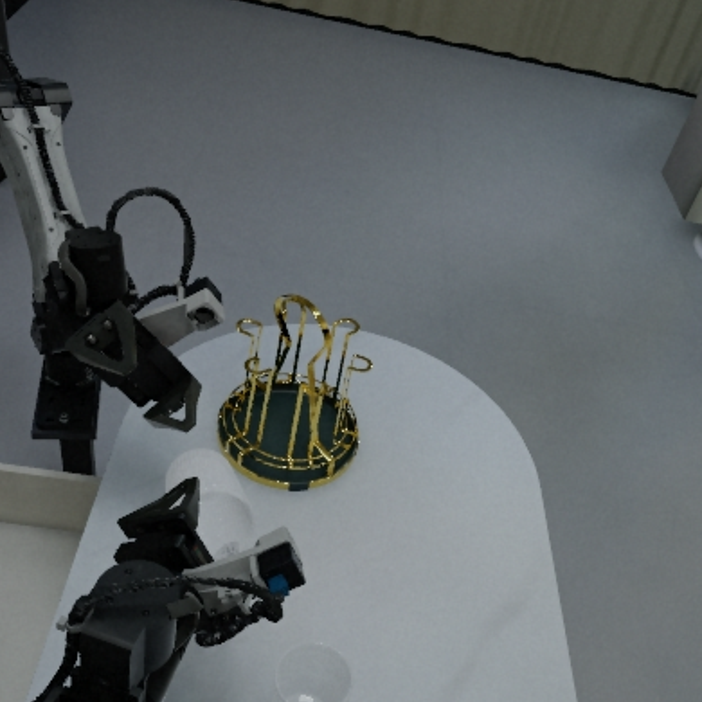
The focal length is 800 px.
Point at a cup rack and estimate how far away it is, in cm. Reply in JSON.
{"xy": [287, 440], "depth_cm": 113.6}
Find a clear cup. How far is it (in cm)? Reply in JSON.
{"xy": [323, 677], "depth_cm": 84.2}
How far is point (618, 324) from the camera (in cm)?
220.1
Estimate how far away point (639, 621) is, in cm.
150.4
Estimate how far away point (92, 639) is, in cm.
51.3
